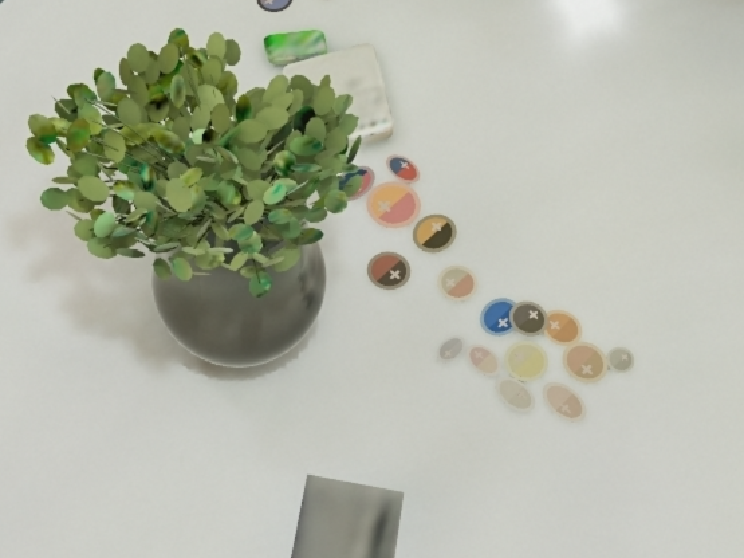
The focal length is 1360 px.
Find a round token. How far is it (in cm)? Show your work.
Position in the image: (523, 403)
Endpoints: (498, 378), (530, 410)
Apparent size = √((530 − 498)² + (410 − 378)²) = 45 px
Real size ≈ 5.3 cm
Depth = focal length × real size ÷ apparent size = 1360 × 5.3 ÷ 45 = 160.2 cm
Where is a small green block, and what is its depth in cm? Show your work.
Position in the image: (279, 50)
Endpoints: (265, 50), (325, 43)
Apparent size = √((325 − 265)² + (50 − 43)²) = 60 px
Real size ≈ 8.2 cm
Depth = focal length × real size ÷ apparent size = 1360 × 8.2 ÷ 60 = 185.9 cm
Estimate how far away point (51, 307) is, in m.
1.646
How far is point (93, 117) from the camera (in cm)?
137.4
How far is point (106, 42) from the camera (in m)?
1.862
